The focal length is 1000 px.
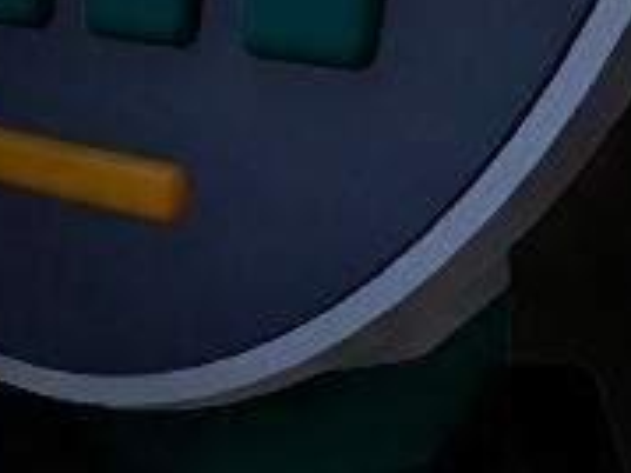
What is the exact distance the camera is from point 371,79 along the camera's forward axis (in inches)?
1.66

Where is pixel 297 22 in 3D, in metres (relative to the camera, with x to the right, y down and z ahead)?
(-0.001, -0.009, 0.043)

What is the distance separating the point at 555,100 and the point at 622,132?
0.448 ft

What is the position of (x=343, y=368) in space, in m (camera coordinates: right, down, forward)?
(0.002, 0.008, 0.062)

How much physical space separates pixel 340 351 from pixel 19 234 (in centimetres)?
2.1

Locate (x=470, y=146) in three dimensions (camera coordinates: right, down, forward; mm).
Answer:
(6, -4, 40)

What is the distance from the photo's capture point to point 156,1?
48 mm

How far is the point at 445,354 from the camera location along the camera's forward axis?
65 mm

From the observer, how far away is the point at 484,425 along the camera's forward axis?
0.073 m

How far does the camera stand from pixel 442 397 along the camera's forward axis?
2.58 inches

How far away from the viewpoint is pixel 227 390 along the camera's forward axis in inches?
1.89

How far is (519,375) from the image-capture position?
0.226 feet

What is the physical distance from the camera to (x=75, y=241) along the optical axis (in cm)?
5.3

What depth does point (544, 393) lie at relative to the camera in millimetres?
67
